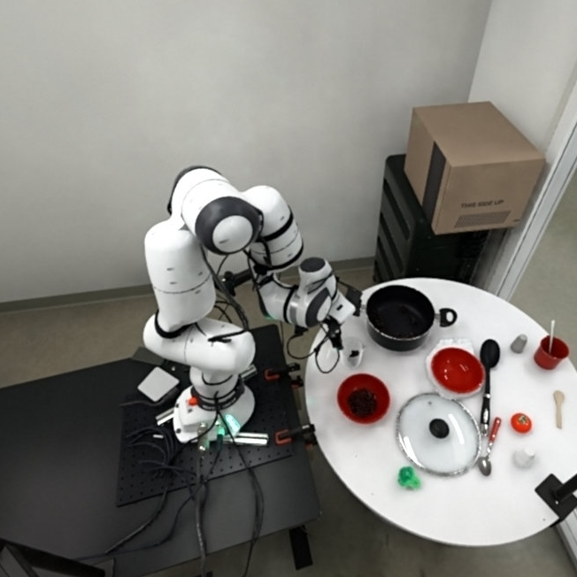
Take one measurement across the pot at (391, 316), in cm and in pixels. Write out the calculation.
Actual size ≈ 25.8 cm
Endpoints: (370, 337), (427, 297)
Size in the image = √((427 - 370)² + (337 - 297)²) = 70 px
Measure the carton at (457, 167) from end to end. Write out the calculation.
Actual size ≈ 57.4 cm
Endpoints: (405, 172), (545, 161)
Size in the image = √((545 - 405)² + (172 - 161)²) = 140 px
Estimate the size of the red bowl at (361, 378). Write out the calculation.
Actual size ≈ 16.3 cm
Endpoints: (337, 398), (390, 398)
Size in the image = 390 - 337 = 53 px
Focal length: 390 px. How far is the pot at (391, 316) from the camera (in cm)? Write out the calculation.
Depth = focal length · actual size / size in the image = 390 · 25.8 / 70 = 143.7 cm
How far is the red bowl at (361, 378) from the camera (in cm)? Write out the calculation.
Depth = focal length · actual size / size in the image = 390 · 16.3 / 53 = 119.9 cm
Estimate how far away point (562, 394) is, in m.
1.243
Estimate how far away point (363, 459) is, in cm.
112.6
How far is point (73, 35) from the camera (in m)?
1.474
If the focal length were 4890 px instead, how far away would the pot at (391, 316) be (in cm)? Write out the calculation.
Depth = focal length · actual size / size in the image = 4890 · 25.8 / 70 = 1802.3 cm
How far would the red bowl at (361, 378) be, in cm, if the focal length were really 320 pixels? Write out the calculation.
Depth = focal length · actual size / size in the image = 320 · 16.3 / 53 = 98.4 cm
